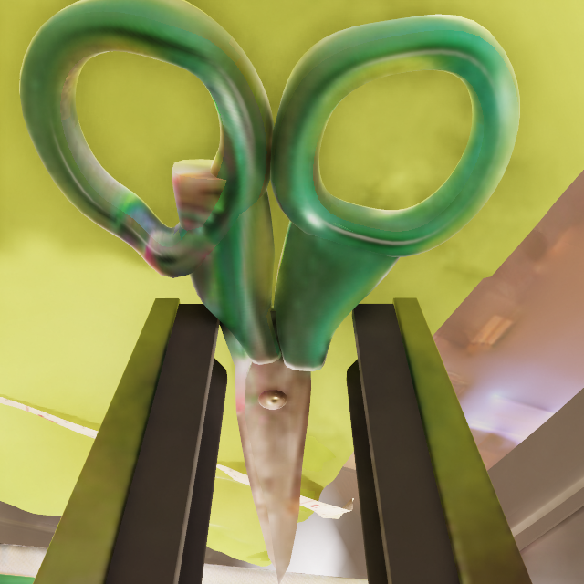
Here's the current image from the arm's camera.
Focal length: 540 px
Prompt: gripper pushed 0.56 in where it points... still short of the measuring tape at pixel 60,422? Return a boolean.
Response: true

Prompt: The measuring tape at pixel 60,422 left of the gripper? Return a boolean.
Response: true

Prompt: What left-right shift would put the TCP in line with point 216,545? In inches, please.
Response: left by 1.1 in

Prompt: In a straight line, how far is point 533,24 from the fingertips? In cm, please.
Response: 7.5 cm

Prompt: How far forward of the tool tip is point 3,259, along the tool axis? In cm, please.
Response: 3.1 cm

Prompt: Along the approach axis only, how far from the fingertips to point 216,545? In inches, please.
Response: 1.2 in

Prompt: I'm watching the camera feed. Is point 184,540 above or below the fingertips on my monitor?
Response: below

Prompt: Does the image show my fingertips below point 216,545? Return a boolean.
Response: false

